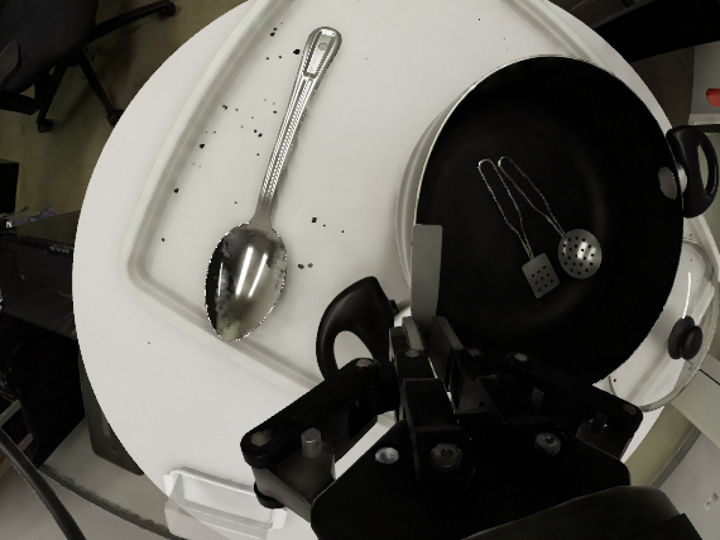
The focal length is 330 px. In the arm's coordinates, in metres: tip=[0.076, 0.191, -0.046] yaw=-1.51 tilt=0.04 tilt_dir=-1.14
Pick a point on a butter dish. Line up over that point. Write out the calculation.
Butter dish: pixel (173, 474)
Spot straight below the gripper: (410, 312)
Error right in the picture ≈ -0.280 m
Error up in the picture ≈ -0.269 m
Picture right, in the arm's axes = (cos(yaw), sin(yaw)) = (cos(-1.51), sin(-1.51)) = (0.061, -0.998)
Picture up, in the arm's axes = (-sin(yaw), cos(yaw)) = (0.998, 0.061)
Move = error right × picture right + error up × picture up = -0.280 × (0.061, -0.998) + (-0.269) × (0.998, 0.061) = (-0.286, 0.263) m
Target = tip + move = (0.076, 0.191) + (-0.286, 0.263) = (-0.210, 0.454) m
Length of the move = √((-0.286)² + 0.263²) = 0.389 m
Lined up before the move (within 0.02 m)? 0.389 ≥ 0.02, so no
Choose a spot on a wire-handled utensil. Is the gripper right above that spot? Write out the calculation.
Wire-handled utensil: pixel (586, 251)
Spot straight below the gripper: (410, 312)
Error right in the picture ≈ 0.203 m
Error up in the picture ≈ 0.025 m
Picture right, in the arm's axes = (cos(yaw), sin(yaw)) = (cos(-1.51), sin(-1.51)) = (0.061, -0.998)
Picture up, in the arm's axes = (-sin(yaw), cos(yaw)) = (0.998, 0.061)
Move = error right × picture right + error up × picture up = 0.203 × (0.061, -0.998) + 0.025 × (0.998, 0.061) = (0.037, -0.201) m
Target = tip + move = (0.076, 0.191) + (0.037, -0.201) = (0.113, -0.010) m
Length of the move = √(0.037² + (-0.201)²) = 0.204 m
Lined up (within 0.02 m)? 0.204 ≥ 0.02, so no
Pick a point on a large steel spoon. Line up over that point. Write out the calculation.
Large steel spoon: pixel (238, 306)
Spot straight below the gripper: (410, 312)
Error right in the picture ≈ -0.133 m
Error up in the picture ≈ -0.024 m
Picture right, in the arm's axes = (cos(yaw), sin(yaw)) = (cos(-1.51), sin(-1.51)) = (0.061, -0.998)
Picture up, in the arm's axes = (-sin(yaw), cos(yaw)) = (0.998, 0.061)
Move = error right × picture right + error up × picture up = -0.133 × (0.061, -0.998) + (-0.024) × (0.998, 0.061) = (-0.032, 0.131) m
Target = tip + move = (0.076, 0.191) + (-0.032, 0.131) = (0.044, 0.322) m
Length of the move = √((-0.032)² + 0.131²) = 0.135 m
Lined up before the move (within 0.02 m)? 0.135 ≥ 0.02, so no
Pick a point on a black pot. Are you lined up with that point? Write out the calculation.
Black pot: pixel (590, 151)
Spot straight below the gripper: (410, 312)
Error right in the picture ≈ 0.196 m
Error up in the picture ≈ 0.124 m
Picture right, in the arm's axes = (cos(yaw), sin(yaw)) = (cos(-1.51), sin(-1.51)) = (0.061, -0.998)
Picture up, in the arm's axes = (-sin(yaw), cos(yaw)) = (0.998, 0.061)
Move = error right × picture right + error up × picture up = 0.196 × (0.061, -0.998) + 0.124 × (0.998, 0.061) = (0.136, -0.188) m
Target = tip + move = (0.076, 0.191) + (0.136, -0.188) = (0.212, 0.003) m
Length of the move = √(0.136² + (-0.188)²) = 0.232 m
Lined up (within 0.02 m)? 0.232 ≥ 0.02, so no
